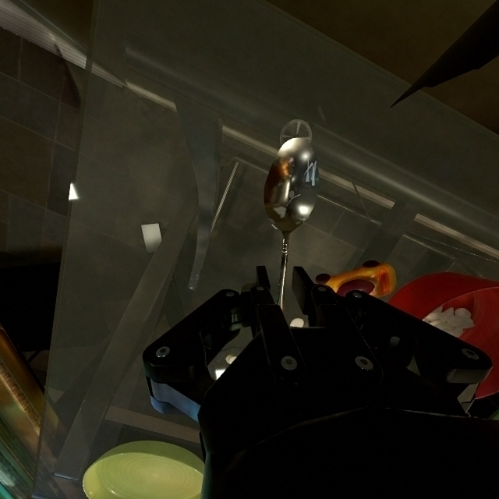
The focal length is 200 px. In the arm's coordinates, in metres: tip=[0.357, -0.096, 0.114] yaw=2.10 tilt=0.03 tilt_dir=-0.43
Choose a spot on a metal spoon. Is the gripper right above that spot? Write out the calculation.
Metal spoon: pixel (288, 202)
Spot straight below the gripper: (274, 263)
Error right in the picture ≈ 0.008 m
Error up in the picture ≈ 0.058 m
Picture right, in the arm's axes = (cos(yaw), sin(yaw)) = (cos(2.10), sin(2.10)) = (-0.505, 0.863)
Picture up, in the arm's axes = (-sin(yaw), cos(yaw)) = (-0.863, -0.505)
Move = error right × picture right + error up × picture up = 0.008 × (-0.505, 0.863) + 0.058 × (-0.863, -0.505) = (-0.054, -0.022) m
New position = tip + move = (0.357, -0.096) + (-0.054, -0.022) = (0.303, -0.118) m
Length of the move = √((-0.054)² + (-0.022)²) = 0.058 m
Lined up (within 0.02 m)? 0.058 ≥ 0.02, so no
